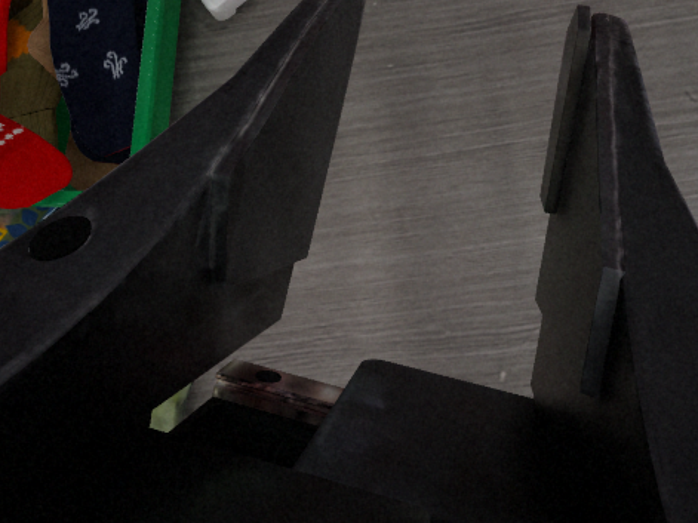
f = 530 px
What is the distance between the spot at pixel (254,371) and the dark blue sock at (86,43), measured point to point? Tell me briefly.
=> Looks like 451mm.
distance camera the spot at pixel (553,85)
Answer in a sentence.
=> I'd estimate 436mm.
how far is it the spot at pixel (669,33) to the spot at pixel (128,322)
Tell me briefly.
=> roughly 513mm
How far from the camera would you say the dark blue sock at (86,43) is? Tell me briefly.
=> Around 461mm.
